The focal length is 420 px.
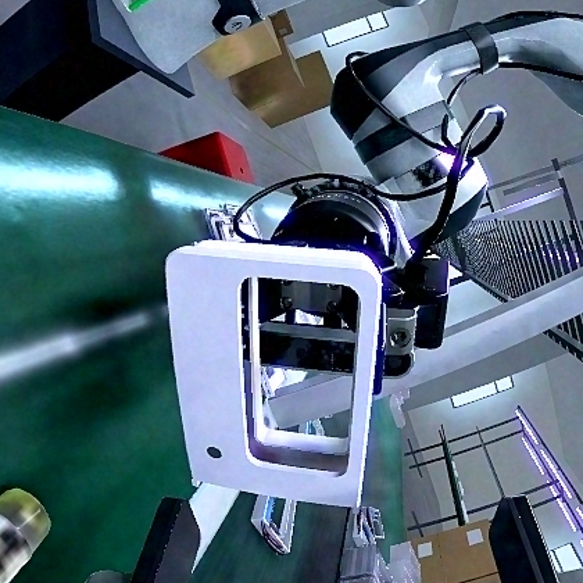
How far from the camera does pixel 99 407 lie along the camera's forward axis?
0.848ft

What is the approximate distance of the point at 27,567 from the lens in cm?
15.7

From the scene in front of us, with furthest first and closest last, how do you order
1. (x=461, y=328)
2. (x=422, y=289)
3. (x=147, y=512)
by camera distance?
1. (x=461, y=328)
2. (x=147, y=512)
3. (x=422, y=289)

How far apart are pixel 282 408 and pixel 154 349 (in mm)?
223

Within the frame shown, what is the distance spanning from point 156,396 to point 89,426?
8.1cm

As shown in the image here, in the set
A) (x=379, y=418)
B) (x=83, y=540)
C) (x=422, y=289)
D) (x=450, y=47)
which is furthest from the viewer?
(x=379, y=418)

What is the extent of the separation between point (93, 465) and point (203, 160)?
1329 millimetres

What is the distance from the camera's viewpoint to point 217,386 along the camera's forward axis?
138 millimetres

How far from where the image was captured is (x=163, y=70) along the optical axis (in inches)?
17.98

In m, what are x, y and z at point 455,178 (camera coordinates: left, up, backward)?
(-0.063, 0.043, -0.149)

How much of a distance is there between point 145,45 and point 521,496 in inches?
20.39

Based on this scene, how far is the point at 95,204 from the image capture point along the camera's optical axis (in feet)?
1.030

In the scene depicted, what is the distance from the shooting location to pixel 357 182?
307 mm

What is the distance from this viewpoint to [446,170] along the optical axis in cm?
32.4

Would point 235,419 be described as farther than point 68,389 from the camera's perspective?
No

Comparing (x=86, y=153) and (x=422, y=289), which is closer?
(x=422, y=289)

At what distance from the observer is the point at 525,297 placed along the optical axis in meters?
0.452

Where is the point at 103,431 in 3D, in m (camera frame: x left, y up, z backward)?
(0.126, -0.095, -0.254)

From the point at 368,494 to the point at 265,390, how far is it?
467 mm

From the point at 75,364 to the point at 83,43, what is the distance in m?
0.380

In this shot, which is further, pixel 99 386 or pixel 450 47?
pixel 450 47

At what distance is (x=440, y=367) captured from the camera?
0.467 meters

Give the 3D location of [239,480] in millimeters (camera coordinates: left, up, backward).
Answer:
(21, -73, -152)
